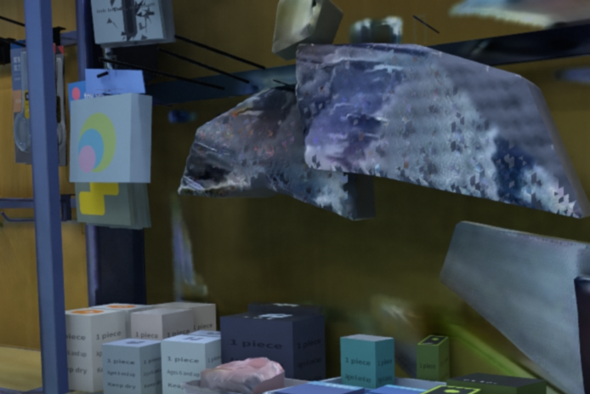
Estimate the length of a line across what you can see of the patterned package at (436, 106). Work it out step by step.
Actual size ≈ 37.0 cm
Endpoints: (296, 80), (557, 129)
Apparent size = √((557 - 296)² + (129 - 80)²) = 266 px
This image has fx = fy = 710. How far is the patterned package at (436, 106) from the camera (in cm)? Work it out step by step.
Depth = focal length × actual size / apparent size = 710 × 37.0 / 266 = 98.8 cm
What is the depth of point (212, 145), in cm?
112.7
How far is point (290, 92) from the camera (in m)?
1.113
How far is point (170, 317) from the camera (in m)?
1.270
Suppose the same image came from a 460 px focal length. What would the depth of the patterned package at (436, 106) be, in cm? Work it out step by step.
Depth = focal length × actual size / apparent size = 460 × 37.0 / 266 = 64.0 cm
